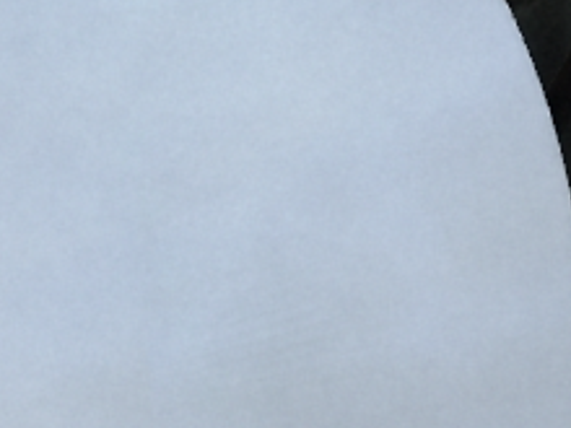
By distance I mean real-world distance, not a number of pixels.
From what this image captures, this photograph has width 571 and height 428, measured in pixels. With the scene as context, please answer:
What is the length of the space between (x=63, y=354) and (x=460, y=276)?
200 millimetres

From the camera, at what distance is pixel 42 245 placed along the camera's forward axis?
519 millimetres

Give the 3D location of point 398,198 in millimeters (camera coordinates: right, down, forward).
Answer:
(53, -7, 549)

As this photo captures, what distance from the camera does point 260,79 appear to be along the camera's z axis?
51.2cm

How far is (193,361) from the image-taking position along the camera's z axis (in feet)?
1.836

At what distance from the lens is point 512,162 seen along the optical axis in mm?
555

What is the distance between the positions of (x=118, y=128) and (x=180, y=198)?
0.046 m

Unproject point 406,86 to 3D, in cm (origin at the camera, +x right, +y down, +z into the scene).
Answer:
(5.4, -5.8, 52.8)

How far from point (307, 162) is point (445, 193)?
0.231 feet

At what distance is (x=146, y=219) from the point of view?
0.525 metres

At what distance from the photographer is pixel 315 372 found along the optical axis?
0.577 m

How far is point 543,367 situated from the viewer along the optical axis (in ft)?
1.983

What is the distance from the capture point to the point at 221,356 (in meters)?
0.562

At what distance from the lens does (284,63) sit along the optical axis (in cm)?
51.1

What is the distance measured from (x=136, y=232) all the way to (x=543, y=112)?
199 mm

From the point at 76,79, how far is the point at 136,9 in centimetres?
4.1

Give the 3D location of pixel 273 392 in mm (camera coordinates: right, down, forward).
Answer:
(-6, 91, 576)
